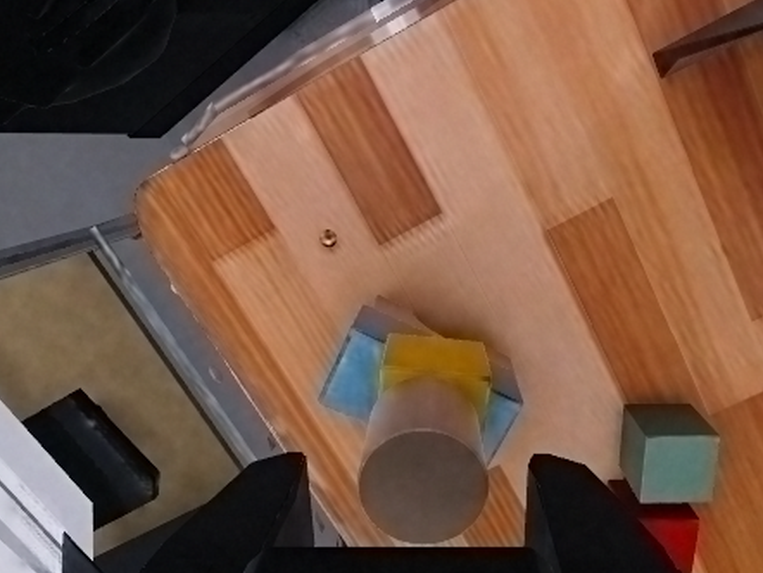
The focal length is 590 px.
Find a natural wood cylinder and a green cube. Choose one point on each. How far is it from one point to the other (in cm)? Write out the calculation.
Natural wood cylinder: at (441, 449), depth ≈ 12.7 cm
Green cube: at (665, 447), depth ≈ 22.6 cm
Offset across the image ≈ 8.9 cm
Depth offset = 22.6 - 12.7 = 9.9 cm
Total distance = √(offset across the image² + depth offset²) = √(8.9² + 9.9²) = 13.3 cm
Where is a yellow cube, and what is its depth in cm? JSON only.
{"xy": [399, 351], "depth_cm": 16.6}
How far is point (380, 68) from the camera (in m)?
0.215
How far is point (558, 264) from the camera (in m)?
0.235
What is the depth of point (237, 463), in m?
0.678
